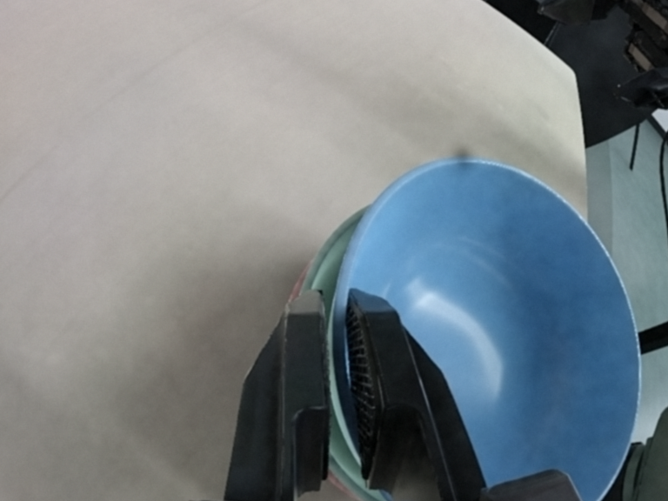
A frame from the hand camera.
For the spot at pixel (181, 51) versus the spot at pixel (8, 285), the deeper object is the spot at pixel (181, 51).
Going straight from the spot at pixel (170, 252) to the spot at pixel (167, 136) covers 8.0 cm.
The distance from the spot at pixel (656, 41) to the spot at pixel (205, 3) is 37.6 cm.
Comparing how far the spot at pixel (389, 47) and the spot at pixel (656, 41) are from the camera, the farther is the spot at pixel (389, 47).
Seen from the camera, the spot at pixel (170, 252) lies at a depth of 18.5 cm.
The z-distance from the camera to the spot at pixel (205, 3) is 27.8 cm.
